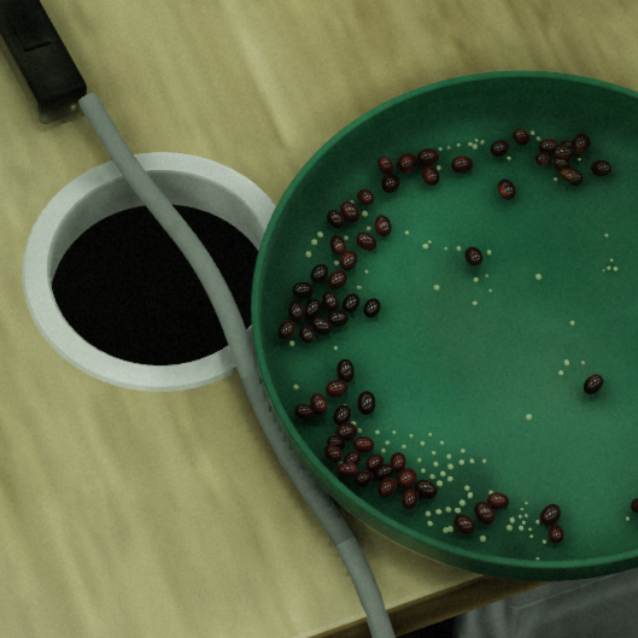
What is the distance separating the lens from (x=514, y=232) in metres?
0.981

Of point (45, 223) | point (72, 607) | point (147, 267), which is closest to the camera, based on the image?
point (72, 607)

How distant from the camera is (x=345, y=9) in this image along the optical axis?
1.027m

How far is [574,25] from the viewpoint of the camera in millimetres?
1026

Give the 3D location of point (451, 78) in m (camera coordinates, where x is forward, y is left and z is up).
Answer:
(0.985, -0.045, 0.081)

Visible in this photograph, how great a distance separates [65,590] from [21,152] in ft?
0.539

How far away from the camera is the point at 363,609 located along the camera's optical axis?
0.914 m

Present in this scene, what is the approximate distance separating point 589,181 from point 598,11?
2.86 inches

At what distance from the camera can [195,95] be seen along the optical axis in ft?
3.304

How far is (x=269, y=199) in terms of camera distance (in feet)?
3.232

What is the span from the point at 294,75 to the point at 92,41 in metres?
0.072

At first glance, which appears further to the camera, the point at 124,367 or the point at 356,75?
the point at 356,75

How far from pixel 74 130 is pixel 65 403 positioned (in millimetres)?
105

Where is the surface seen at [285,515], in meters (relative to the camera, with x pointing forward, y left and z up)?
(0.929, 0.011, -0.063)

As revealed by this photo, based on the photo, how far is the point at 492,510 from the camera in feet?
3.029

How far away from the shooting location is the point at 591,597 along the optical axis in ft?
3.757

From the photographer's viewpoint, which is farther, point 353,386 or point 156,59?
point 156,59

